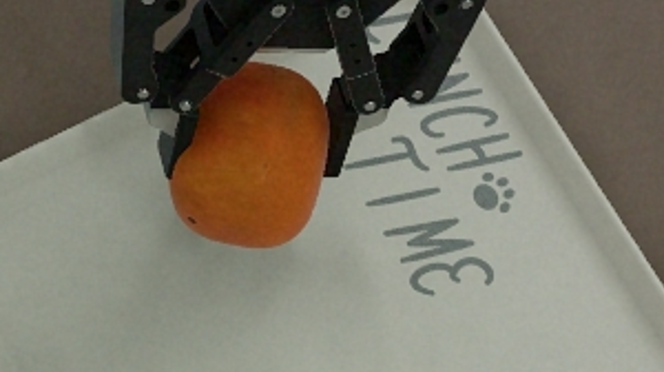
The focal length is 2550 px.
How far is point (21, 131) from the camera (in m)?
1.123
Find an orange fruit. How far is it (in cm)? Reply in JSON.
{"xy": [233, 180], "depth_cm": 98.6}
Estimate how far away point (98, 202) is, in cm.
108.3
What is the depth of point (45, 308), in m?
1.066
